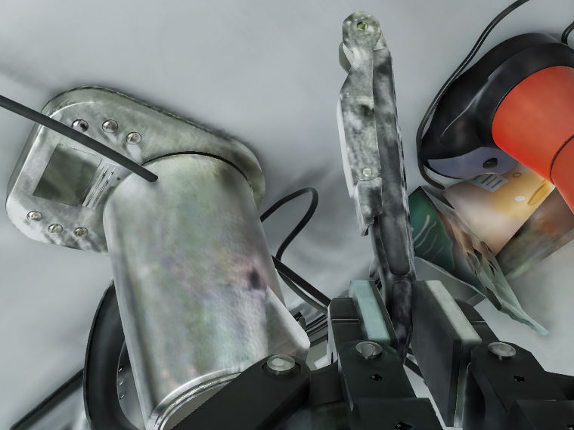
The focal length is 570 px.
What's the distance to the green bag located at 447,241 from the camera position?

about 24.1 inches

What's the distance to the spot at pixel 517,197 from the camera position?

about 26.2 inches

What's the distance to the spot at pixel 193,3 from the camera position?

about 17.9 inches

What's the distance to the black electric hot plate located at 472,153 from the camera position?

about 24.2 inches

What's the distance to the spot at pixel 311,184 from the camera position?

about 24.4 inches

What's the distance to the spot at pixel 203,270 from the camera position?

about 16.4 inches

